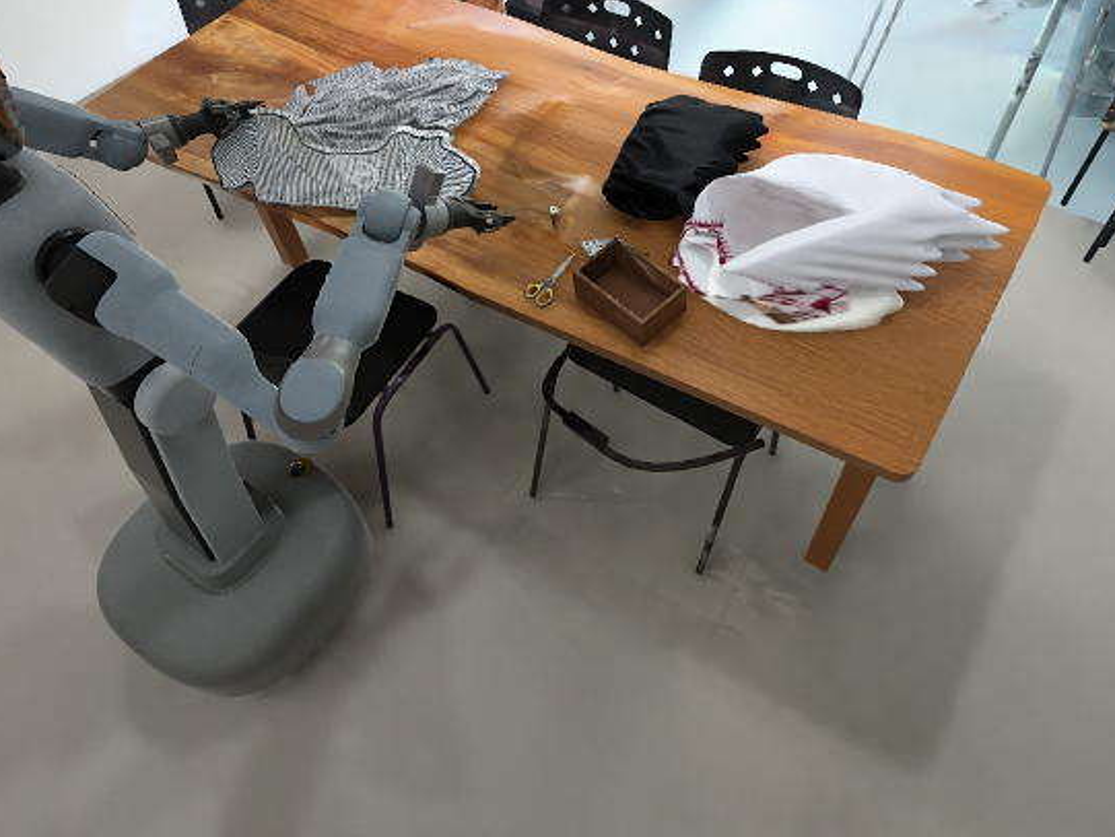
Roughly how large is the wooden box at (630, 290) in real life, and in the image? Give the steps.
Physical span ~ 21.8 cm
Opposite edges: (589, 257), (671, 322)
Span in the image = sqrt((671 - 589)**2 + (322 - 257)**2) = 105 px
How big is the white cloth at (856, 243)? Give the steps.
Physical span ~ 67.0 cm
Opposite edges: (676, 243), (1001, 243)
Span in the image = 1001 - 676 = 325 px
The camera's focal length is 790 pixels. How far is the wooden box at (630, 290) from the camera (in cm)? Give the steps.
Distance = focal length * physical span / span in the image = 790 * 21.8 / 105 = 164.0 cm
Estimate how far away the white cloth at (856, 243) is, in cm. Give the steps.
Distance = focal length * physical span / span in the image = 790 * 67.0 / 325 = 162.9 cm
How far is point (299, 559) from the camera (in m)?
1.861
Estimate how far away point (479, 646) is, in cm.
199.4
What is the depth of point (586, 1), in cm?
245.0
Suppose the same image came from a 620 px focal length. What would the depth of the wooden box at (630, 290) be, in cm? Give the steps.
Distance = focal length * physical span / span in the image = 620 * 21.8 / 105 = 128.7 cm
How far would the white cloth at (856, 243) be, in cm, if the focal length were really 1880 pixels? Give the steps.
Distance = focal length * physical span / span in the image = 1880 * 67.0 / 325 = 387.6 cm
